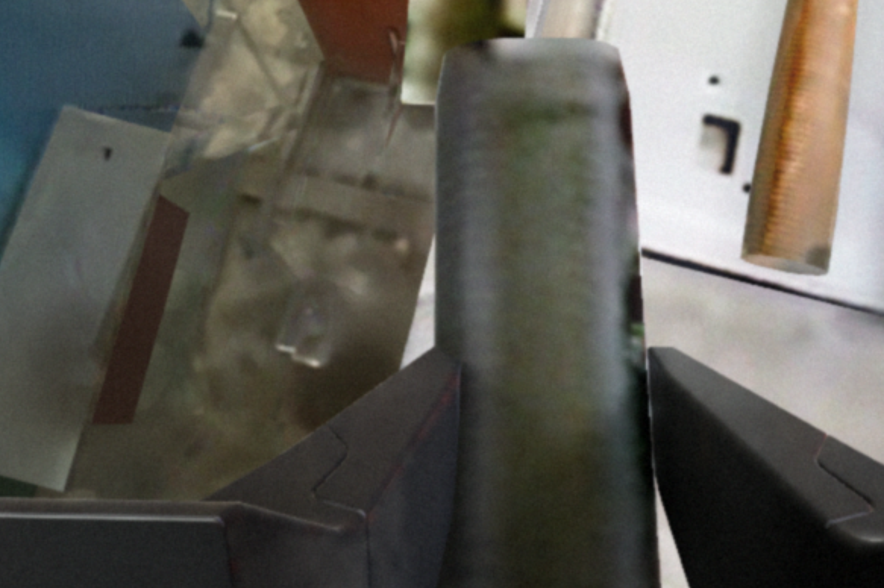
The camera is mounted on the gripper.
> To get the tool pointing straight at the hammer at column 811, row 47, which way do I go and by how much?
a: 103 mm right / 43 mm up b: 103 mm right / 43 mm down c: 103 mm left / 43 mm down d: 103 mm left / 43 mm up
a
> How far should I advance the hand so its fingertips are level with the hammer at column 811, row 47?
a: 160 mm b: 261 mm
a
